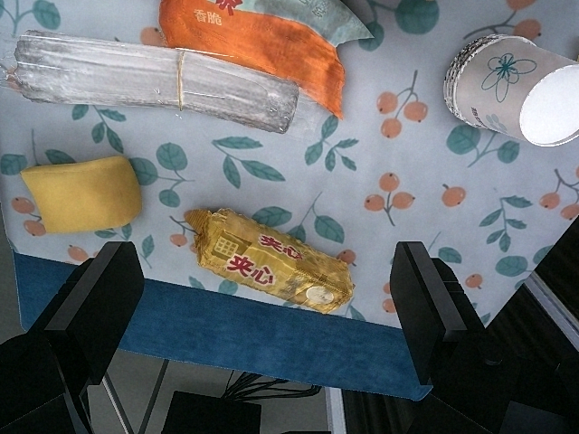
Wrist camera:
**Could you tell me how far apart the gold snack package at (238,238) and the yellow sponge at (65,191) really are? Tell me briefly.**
It's about 0.167 metres.

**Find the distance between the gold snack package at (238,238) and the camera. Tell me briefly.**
The depth is 0.349 metres.

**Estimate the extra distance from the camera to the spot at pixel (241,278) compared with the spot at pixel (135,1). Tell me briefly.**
Approximately 0.083 metres.

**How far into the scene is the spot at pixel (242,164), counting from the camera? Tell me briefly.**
0.358 metres or so.

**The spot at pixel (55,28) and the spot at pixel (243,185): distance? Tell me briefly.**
0.206 metres or so.

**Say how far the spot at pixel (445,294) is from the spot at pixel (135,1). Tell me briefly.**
About 0.319 metres apart.

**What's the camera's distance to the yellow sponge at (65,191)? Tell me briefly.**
0.336 metres, roughly.

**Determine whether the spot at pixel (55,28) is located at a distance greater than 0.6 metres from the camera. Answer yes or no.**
no

